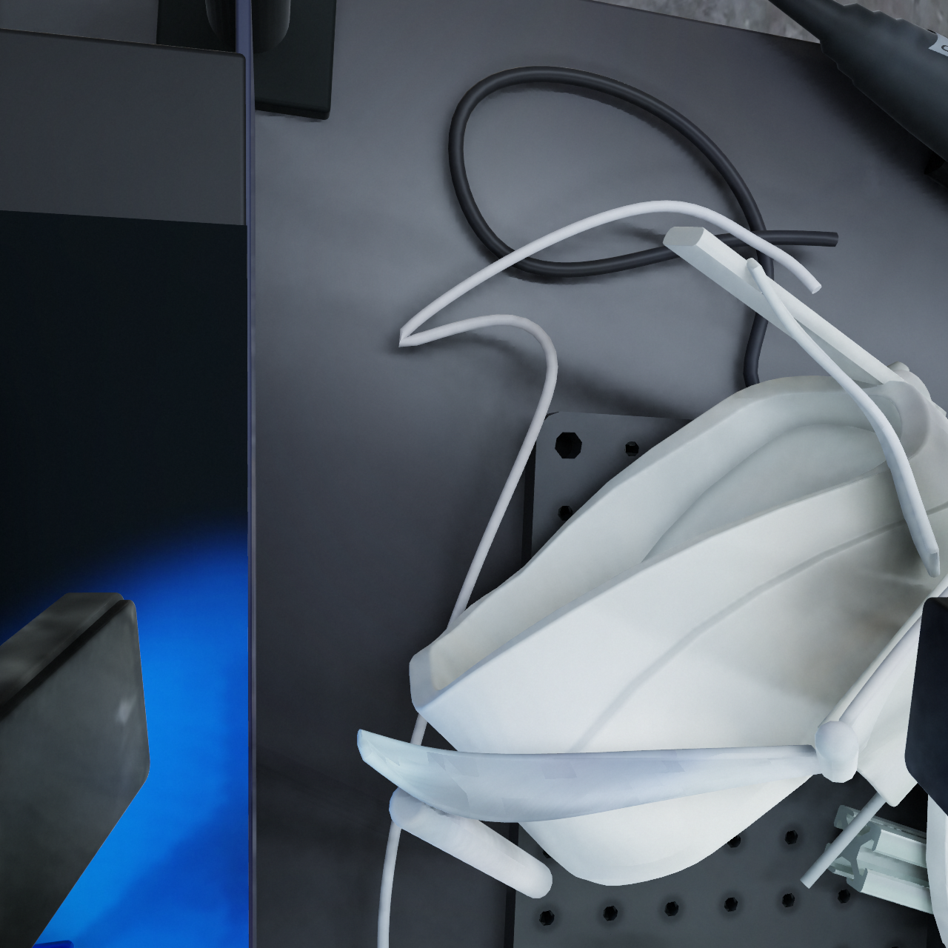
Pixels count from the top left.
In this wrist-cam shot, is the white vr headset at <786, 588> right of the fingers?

yes

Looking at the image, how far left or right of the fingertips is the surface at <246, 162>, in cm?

Probably 7 centimetres left.

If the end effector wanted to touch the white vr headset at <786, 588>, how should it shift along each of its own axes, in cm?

The gripper should go 8 centimetres right, 4 centimetres down and 13 centimetres forward.

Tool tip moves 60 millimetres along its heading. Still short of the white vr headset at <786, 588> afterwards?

yes

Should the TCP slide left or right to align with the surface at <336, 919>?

Left!

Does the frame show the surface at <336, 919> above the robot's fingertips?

No.

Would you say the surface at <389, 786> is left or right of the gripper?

Confirmed: left.

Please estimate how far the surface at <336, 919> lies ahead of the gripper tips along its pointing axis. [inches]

7 inches forward.

